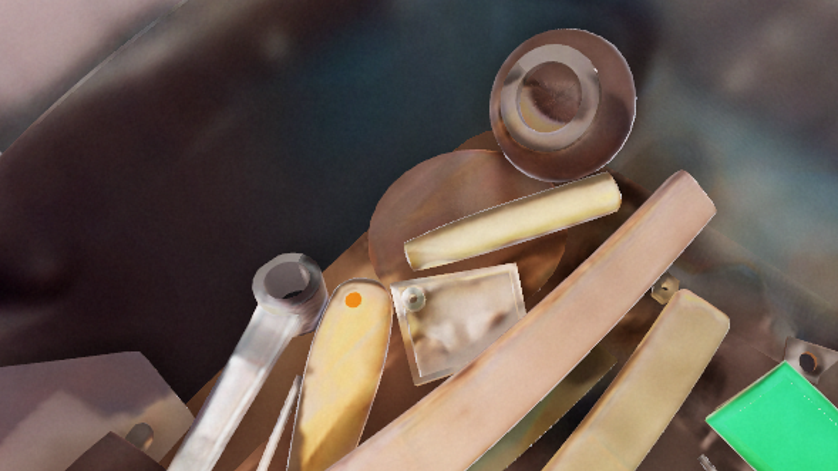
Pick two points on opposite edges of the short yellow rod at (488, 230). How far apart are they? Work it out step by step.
Actual size ≈ 9.1 cm
Opposite edges: (407, 257), (618, 188)
Size in pixels = √((618 - 407)² + (257 - 188)²) = 222 px
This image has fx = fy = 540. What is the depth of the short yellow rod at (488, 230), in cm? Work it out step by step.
Depth = focal length · actual size / size in pixels = 540 · 9.1 / 222 = 22.1 cm
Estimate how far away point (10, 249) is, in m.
0.128
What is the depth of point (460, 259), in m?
0.218
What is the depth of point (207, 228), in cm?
18.7
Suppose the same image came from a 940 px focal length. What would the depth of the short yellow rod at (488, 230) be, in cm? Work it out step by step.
Depth = focal length · actual size / size in pixels = 940 · 9.1 / 222 = 38.5 cm
